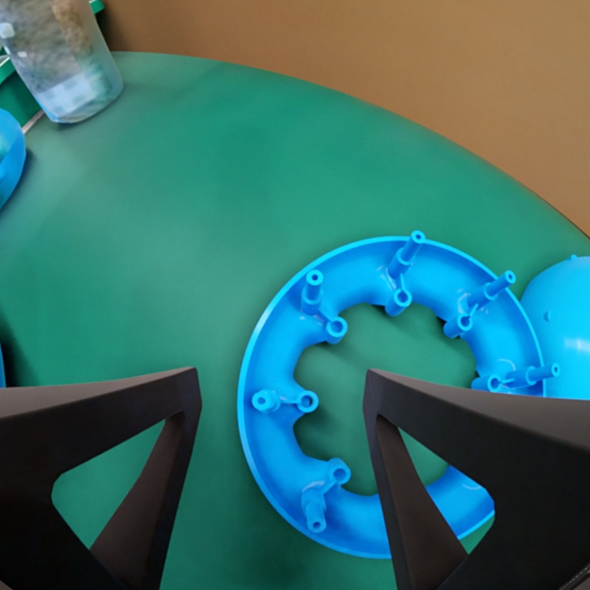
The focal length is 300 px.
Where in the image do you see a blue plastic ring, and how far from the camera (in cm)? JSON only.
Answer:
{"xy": [302, 501], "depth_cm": 7.6}

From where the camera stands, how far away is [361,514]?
0.273ft

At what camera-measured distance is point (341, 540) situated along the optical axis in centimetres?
7.1

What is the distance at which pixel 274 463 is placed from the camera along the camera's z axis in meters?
0.087

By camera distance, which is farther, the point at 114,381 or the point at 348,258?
the point at 348,258

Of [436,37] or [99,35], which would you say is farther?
[99,35]

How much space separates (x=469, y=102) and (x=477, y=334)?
0.135m

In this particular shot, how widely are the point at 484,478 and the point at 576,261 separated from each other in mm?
143

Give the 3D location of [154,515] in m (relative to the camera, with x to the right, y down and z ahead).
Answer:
(-0.031, 0.049, 0.049)

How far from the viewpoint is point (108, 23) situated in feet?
0.649

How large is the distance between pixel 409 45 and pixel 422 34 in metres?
0.012

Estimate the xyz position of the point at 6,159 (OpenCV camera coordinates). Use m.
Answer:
(-0.212, -0.096, 0.129)

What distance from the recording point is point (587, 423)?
1.8 cm

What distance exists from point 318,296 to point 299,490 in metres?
0.064

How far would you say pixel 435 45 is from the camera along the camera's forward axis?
0.367 feet

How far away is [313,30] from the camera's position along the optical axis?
14.2cm

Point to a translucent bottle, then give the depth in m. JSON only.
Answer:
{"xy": [71, 41], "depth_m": 0.114}

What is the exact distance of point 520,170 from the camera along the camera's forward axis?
0.143 meters

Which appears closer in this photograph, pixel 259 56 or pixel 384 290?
pixel 384 290
